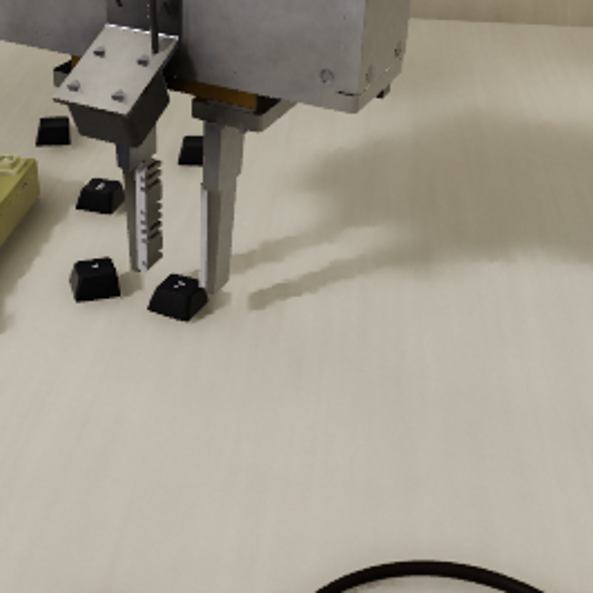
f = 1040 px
How far is point (36, 241) from where the picture was taken?
About 440 mm.

How far is point (161, 331) from where the picture was taken?
About 388 mm.

How far is point (261, 1) from where the picture was taken?
About 303 mm.

